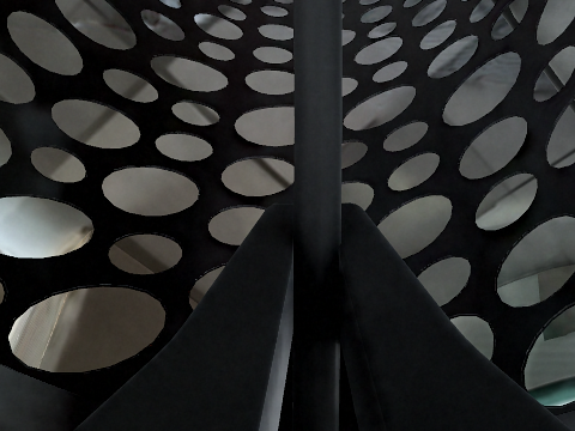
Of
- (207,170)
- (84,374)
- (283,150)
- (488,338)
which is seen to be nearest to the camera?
(84,374)

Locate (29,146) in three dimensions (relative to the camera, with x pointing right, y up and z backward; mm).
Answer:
(-122, 33, -321)

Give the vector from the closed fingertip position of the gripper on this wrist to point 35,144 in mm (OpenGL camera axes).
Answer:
(-124, 37, -241)

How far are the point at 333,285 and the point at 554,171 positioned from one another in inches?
12.45

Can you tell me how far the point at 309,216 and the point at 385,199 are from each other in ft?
1.089

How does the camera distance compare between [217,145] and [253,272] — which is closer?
[253,272]

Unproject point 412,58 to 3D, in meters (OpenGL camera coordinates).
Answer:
(0.093, 0.117, -0.496)

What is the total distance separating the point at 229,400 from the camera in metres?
0.041

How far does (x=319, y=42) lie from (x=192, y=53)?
0.424 metres

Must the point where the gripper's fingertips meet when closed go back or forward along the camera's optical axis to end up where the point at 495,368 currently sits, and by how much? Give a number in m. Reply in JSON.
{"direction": "back", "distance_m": 0.040}

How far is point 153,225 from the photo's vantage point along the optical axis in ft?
1.130

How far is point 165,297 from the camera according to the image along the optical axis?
316 millimetres

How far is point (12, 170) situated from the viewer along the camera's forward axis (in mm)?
306

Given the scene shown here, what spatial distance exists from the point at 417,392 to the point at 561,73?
1.904 feet

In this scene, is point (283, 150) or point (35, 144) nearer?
point (35, 144)

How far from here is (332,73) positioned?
2.51 inches

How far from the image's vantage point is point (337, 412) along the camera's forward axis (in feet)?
0.217

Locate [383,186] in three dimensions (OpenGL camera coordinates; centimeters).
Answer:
(5.8, 1.8, -40.0)

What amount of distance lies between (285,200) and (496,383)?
0.352 m

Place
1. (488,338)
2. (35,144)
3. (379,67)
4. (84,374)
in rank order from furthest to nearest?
(488,338)
(379,67)
(35,144)
(84,374)

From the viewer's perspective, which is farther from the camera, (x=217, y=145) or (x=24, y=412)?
(x=217, y=145)

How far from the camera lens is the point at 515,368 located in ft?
0.932

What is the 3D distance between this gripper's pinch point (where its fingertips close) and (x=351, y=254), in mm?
21

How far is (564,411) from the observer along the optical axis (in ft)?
0.855

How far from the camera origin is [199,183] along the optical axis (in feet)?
1.255

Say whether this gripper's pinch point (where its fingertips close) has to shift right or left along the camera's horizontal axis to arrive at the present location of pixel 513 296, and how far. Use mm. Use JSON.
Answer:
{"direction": "right", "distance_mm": 292}

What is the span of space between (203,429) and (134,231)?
0.305 meters
